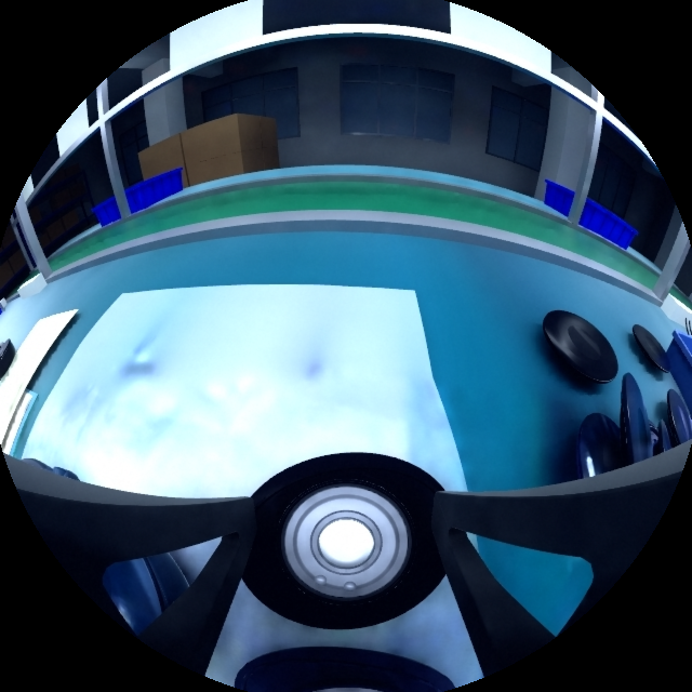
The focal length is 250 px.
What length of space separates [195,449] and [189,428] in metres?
0.011

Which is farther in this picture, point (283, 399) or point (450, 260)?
point (450, 260)

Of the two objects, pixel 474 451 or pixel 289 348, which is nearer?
pixel 474 451

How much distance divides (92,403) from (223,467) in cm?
11.5

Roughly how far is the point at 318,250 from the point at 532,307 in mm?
197

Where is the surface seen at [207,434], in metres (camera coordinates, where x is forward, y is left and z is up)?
(0.094, 0.062, -0.039)

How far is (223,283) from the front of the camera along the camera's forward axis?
0.183m

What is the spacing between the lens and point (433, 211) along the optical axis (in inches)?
13.46

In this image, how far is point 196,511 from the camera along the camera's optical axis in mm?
37

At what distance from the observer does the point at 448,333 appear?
0.141 m

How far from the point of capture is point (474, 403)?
0.107m

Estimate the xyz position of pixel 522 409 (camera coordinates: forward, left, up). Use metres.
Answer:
(0.103, -0.091, -0.033)

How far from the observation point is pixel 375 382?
0.115m

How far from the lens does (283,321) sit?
0.475 feet

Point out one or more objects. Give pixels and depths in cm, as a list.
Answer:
- white mat (209, 407): 10.4 cm

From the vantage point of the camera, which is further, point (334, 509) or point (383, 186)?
point (383, 186)

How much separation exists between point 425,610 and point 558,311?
0.649ft

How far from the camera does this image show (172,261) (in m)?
0.229
